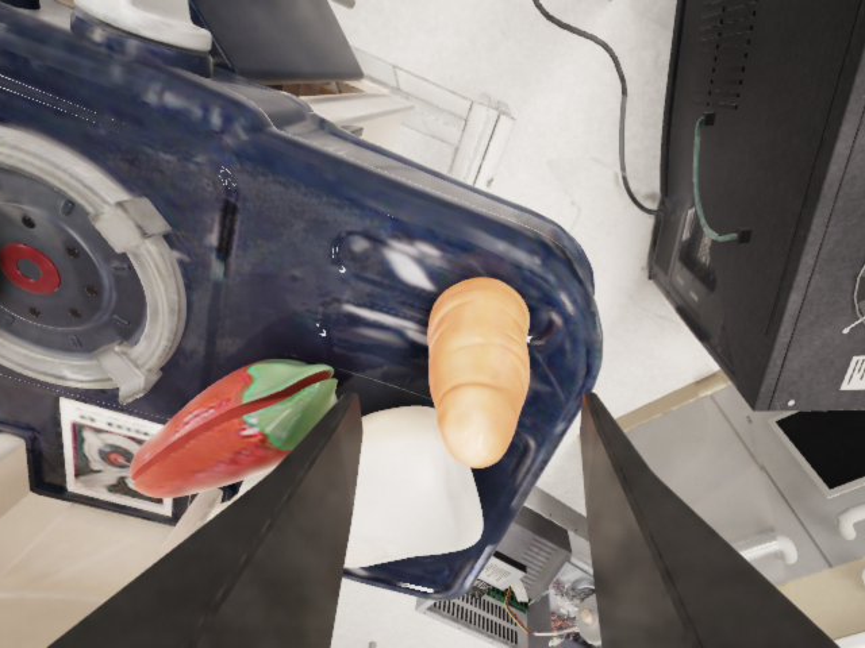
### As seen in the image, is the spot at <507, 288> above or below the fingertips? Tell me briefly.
In the image, the spot at <507, 288> is above the fingertips.

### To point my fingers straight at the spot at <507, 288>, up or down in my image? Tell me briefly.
Pointing the TCP at the spot at <507, 288> means moving it in the image up.

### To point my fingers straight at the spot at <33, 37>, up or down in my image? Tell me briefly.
Pointing the TCP at the spot at <33, 37> means moving it in the image up.

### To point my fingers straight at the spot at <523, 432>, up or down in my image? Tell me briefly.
Pointing the TCP at the spot at <523, 432> means moving it in the image down.

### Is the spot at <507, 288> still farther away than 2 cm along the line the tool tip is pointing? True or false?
true

